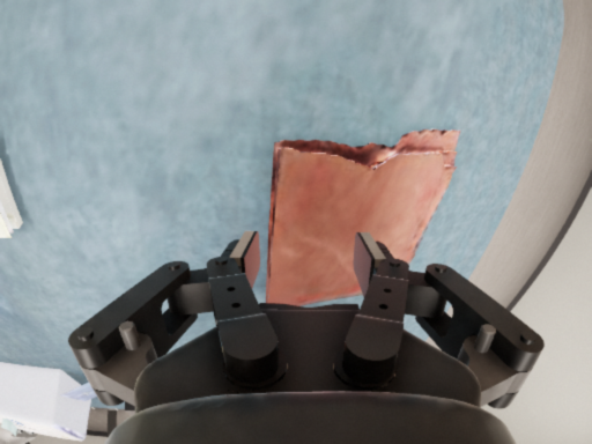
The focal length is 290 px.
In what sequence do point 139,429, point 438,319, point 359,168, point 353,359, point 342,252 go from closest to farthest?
point 139,429
point 353,359
point 438,319
point 359,168
point 342,252

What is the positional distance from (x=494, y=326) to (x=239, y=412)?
7.7cm

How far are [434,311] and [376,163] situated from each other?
0.418ft

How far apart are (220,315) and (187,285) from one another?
40 mm

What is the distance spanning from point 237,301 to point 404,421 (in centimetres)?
6.1

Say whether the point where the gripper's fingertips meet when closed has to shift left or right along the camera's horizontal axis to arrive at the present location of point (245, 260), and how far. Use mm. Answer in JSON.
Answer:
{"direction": "left", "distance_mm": 27}

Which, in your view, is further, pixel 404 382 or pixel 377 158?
pixel 377 158

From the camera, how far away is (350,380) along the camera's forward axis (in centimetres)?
5.4

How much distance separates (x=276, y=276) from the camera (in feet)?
0.823

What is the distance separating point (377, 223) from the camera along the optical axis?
23.8 cm

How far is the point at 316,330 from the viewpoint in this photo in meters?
0.074

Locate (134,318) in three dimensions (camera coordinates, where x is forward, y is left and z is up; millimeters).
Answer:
(75, 49, -29)

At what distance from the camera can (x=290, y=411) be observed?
0.90 inches

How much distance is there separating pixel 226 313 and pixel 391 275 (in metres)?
0.061

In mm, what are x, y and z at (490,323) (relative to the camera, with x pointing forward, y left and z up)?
(68, -57, -30)

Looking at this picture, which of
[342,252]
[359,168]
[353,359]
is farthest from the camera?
[342,252]

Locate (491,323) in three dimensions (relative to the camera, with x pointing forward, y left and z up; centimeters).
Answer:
(6.8, -5.8, -3.0)

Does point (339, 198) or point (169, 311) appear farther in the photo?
point (339, 198)

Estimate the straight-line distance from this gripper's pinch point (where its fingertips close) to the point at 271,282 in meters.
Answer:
0.113

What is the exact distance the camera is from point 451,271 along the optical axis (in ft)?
0.332

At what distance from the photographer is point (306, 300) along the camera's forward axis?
285mm

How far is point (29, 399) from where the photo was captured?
230 millimetres

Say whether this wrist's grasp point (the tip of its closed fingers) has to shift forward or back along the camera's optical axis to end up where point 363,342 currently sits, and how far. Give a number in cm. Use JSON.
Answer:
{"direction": "back", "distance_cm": 9.6}

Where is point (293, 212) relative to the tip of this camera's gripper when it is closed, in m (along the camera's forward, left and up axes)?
(0.056, 0.008, 0.023)

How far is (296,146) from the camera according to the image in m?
0.185

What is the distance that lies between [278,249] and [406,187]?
0.379ft

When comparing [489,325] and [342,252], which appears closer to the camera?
[489,325]
